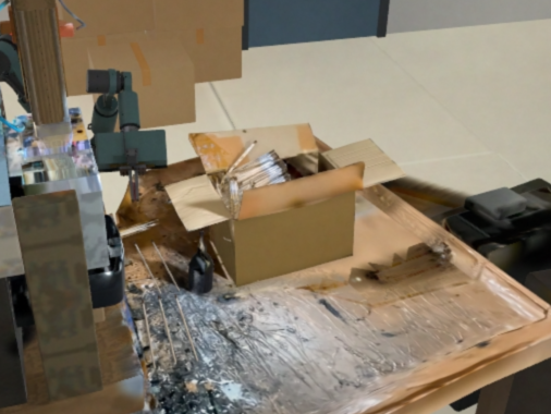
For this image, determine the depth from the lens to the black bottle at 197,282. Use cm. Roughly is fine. The depth is 163 centimetres.
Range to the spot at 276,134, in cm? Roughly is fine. About 185 centimetres.
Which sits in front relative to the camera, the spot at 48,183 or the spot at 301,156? I'd say the spot at 48,183.
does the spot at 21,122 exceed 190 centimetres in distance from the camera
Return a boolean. False
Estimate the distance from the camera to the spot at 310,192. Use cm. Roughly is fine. Looks like 161 centimetres.
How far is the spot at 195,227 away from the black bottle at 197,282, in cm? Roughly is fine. Just about 13 centimetres.
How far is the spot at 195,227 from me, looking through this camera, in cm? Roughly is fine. Roughly 158 centimetres.
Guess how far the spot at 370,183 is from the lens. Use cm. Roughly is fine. 171 centimetres or so.
